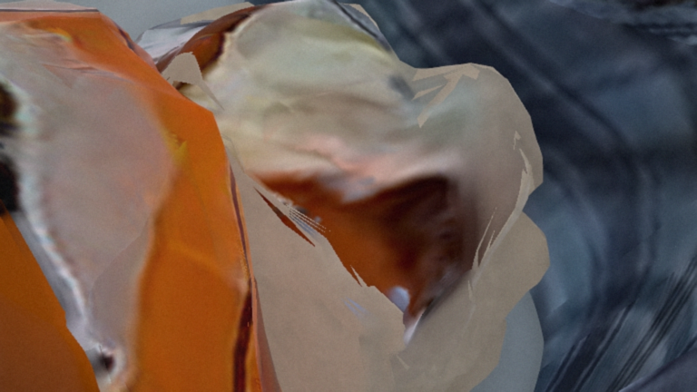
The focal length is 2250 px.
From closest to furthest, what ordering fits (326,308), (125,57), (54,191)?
(54,191) < (125,57) < (326,308)

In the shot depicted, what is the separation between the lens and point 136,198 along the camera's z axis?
1.466 feet

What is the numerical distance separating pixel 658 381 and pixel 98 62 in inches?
5.42

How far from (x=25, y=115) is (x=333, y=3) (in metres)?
0.127

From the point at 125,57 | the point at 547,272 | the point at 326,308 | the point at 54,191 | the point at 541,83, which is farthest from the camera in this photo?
the point at 547,272

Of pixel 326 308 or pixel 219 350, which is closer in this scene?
pixel 219 350

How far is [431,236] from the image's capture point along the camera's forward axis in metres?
0.521

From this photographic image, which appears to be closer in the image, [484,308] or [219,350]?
[219,350]

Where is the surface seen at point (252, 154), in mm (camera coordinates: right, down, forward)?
(-22, -10, 522)

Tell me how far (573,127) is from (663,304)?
0.054m

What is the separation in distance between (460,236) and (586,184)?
6.4 centimetres

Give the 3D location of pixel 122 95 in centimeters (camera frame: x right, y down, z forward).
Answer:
(-4.7, -2.1, 46.7)

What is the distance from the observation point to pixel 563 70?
552 mm

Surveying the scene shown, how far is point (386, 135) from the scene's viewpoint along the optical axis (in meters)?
0.532

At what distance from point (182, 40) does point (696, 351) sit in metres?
0.155

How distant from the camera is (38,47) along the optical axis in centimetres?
47.2

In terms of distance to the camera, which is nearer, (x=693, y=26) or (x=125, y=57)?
(x=125, y=57)

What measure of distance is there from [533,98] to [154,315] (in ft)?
0.525

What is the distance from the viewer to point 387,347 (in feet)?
1.696

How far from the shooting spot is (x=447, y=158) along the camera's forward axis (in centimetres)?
53.1

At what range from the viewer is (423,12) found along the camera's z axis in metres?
0.569

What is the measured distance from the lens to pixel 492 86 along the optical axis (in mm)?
537

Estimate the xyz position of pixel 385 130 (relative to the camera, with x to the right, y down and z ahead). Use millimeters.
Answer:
(9, -16, 533)
